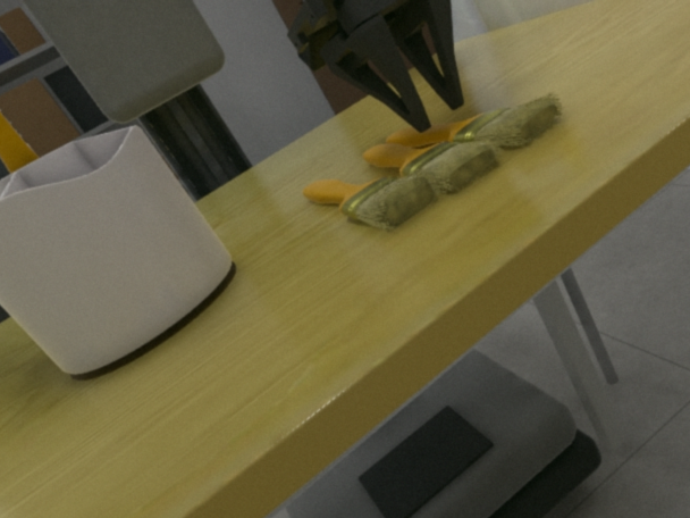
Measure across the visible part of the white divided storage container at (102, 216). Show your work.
Physical size ≈ 12.1 cm
Edge pixels: (30, 163), (159, 345)
Apparent size = √((159 − 30)² + (345 − 163)²) = 223 px
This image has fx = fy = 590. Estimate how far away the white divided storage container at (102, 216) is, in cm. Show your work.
Depth = focal length × physical size / apparent size = 590 × 12.1 / 223 = 32.0 cm
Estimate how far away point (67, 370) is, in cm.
34.8
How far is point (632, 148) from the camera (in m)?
0.260
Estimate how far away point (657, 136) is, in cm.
25.8
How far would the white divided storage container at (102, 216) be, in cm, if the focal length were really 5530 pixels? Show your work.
Depth = focal length × physical size / apparent size = 5530 × 12.1 / 223 = 300.1 cm
